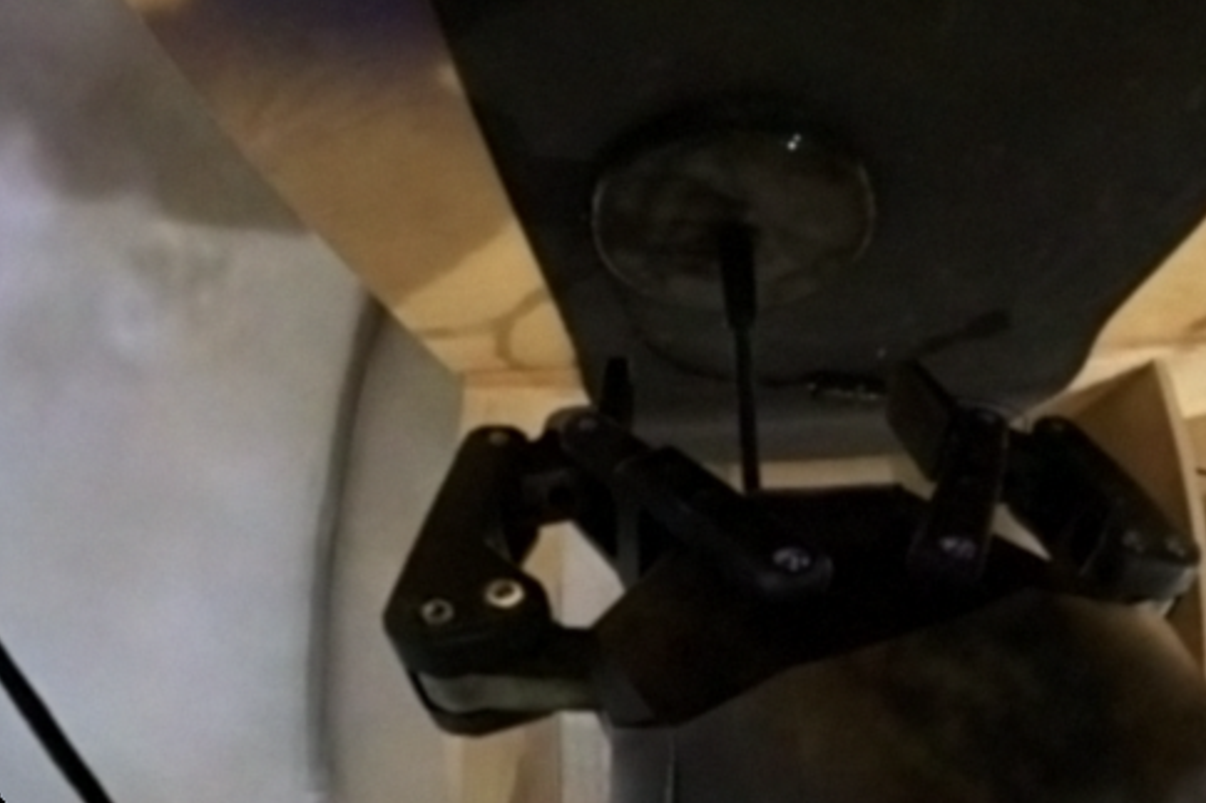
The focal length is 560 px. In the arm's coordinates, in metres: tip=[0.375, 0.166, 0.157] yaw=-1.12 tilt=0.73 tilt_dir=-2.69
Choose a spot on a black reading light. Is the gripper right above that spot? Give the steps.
Black reading light: at (677, 220)
Spot straight below the gripper: (743, 191)
Gap right in the picture ≈ -0.024 m
Gap up in the picture ≈ -0.018 m
Picture right, in the arm's axes = (cos(yaw), sin(yaw)) = (cos(-1.12), sin(-1.12)) = (0.436, -0.900)
Picture up, in the arm's axes = (-sin(yaw), cos(yaw)) = (0.900, 0.436)
Move = gap right × picture right + gap up × picture up = -0.024 × (0.436, -0.900) + (-0.018) × (0.900, 0.436) = (-0.027, 0.014) m
Target = tip + move = (0.375, 0.166) + (-0.027, 0.014) = (0.348, 0.180) m
Distance to move = √((-0.027)² + 0.014²) = 0.030 m
Lined up (within 0.02 m)? 0.030 ≥ 0.02, so no
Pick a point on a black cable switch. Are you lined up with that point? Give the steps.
Black cable switch: at (829, 389)
Spot straight below the gripper: (743, 191)
Gap right in the picture ≈ 0.085 m
Gap up in the picture ≈ -0.183 m
Picture right, in the arm's axes = (cos(yaw), sin(yaw)) = (cos(-1.12), sin(-1.12)) = (0.436, -0.900)
Picture up, in the arm's axes = (-sin(yaw), cos(yaw)) = (0.900, 0.436)
Move = gap right × picture right + gap up × picture up = 0.085 × (0.436, -0.900) + (-0.183) × (0.900, 0.436) = (-0.128, -0.156) m
Target = tip + move = (0.375, 0.166) + (-0.128, -0.156) = (0.247, 0.010) m
Distance to move = √((-0.128)² + (-0.156)²) = 0.202 m
Lined up (within 0.02 m)? 0.202 ≥ 0.02, so no
